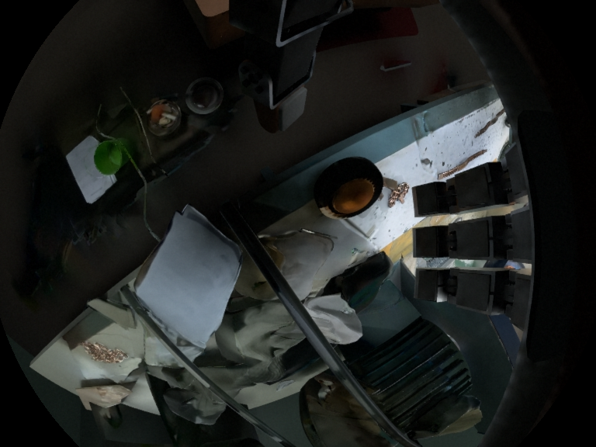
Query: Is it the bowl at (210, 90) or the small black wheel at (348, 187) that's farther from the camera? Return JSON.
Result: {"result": "bowl"}
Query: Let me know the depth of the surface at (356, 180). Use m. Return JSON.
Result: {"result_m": 0.19}
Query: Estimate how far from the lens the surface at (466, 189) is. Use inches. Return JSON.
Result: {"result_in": 5}
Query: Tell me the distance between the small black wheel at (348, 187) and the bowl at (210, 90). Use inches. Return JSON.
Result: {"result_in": 19}
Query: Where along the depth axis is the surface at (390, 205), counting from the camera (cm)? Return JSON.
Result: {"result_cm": 26}
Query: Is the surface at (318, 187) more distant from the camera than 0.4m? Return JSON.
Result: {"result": false}
